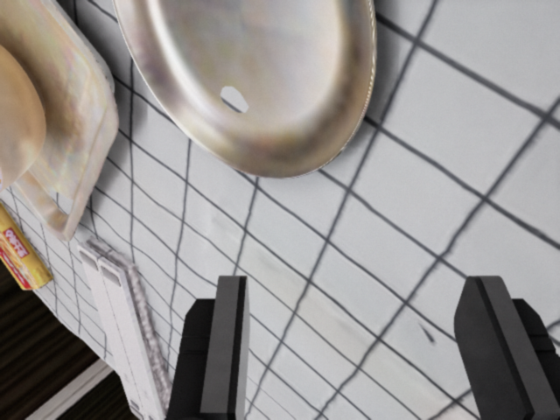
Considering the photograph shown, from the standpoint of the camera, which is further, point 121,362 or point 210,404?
point 121,362

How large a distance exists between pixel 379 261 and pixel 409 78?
92 mm

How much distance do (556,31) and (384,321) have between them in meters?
0.162

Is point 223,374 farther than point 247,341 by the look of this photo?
No

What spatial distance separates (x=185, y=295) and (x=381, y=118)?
25.5 centimetres

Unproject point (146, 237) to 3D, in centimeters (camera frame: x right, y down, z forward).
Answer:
(-9.8, 2.0, 39.9)

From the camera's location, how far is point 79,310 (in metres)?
0.629

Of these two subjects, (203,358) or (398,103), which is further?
(398,103)

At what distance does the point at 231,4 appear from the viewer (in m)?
0.223

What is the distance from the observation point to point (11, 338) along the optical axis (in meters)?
1.153

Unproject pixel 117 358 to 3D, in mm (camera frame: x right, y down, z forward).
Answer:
(-166, 152, 553)

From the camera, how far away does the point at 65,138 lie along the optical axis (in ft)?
1.298

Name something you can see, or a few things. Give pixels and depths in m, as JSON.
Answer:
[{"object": "long white slab", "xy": [132, 332], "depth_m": 0.484}, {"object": "yellow snack box", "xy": [35, 277], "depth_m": 0.615}]

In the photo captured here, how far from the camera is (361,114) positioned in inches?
7.65

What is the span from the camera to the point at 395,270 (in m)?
0.245

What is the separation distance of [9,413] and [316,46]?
3.963ft

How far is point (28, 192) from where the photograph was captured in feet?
1.576

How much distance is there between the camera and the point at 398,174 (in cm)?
21.4
